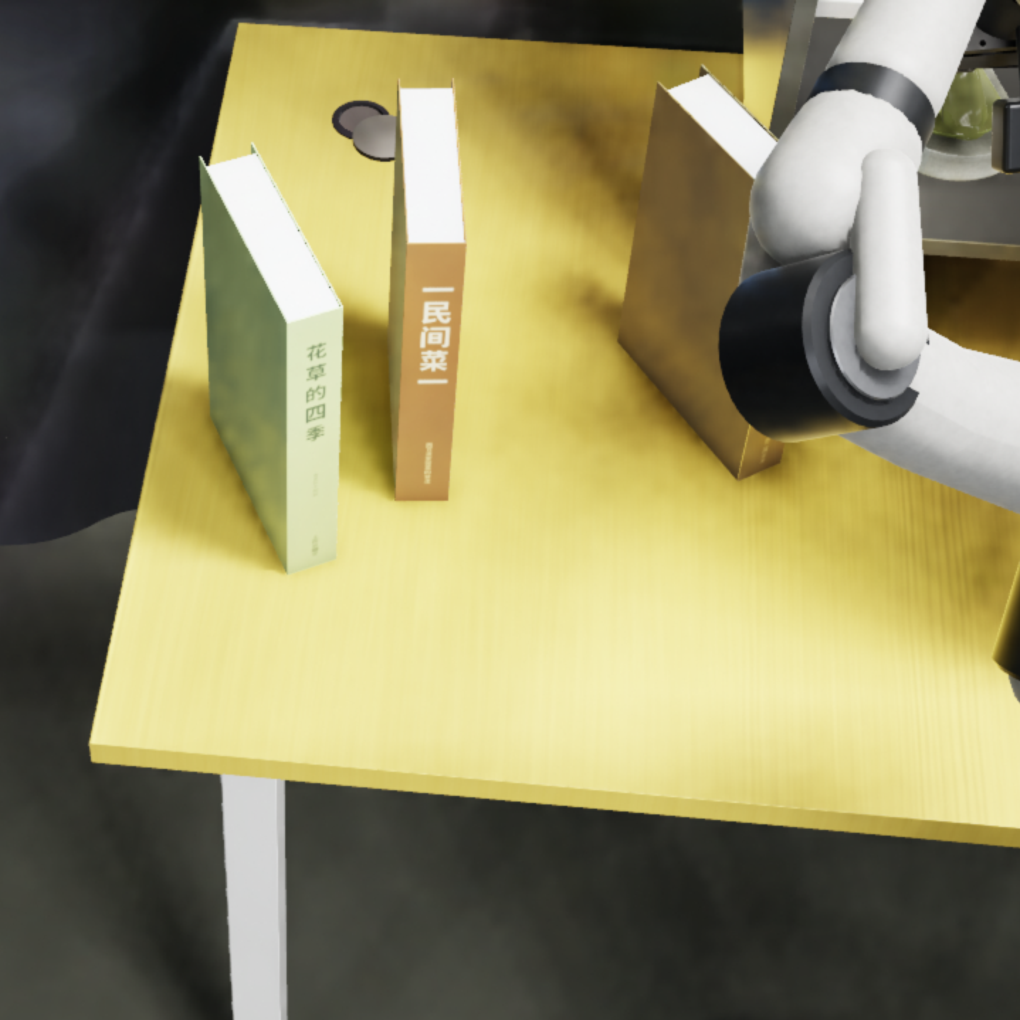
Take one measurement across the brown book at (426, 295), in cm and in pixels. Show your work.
Actual size ≈ 30.8 cm
Endpoints: (418, 500), (435, 89)
Apparent size = √((435 − 418)² + (500 − 89)²) = 411 px
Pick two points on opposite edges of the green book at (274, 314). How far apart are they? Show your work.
Actual size ≈ 30.1 cm
Endpoints: (268, 171), (285, 571)
Apparent size = √((285 − 268)² + (571 − 171)²) = 400 px
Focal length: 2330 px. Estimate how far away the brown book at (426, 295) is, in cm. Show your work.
Depth = focal length × actual size ÷ apparent size = 2330 × 30.8 ÷ 411 = 174.6 cm
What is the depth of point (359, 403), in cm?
183.7
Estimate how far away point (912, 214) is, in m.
1.12
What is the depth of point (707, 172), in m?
1.65
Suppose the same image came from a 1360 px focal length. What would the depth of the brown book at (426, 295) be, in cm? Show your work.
Depth = focal length × actual size ÷ apparent size = 1360 × 30.8 ÷ 411 = 101.9 cm
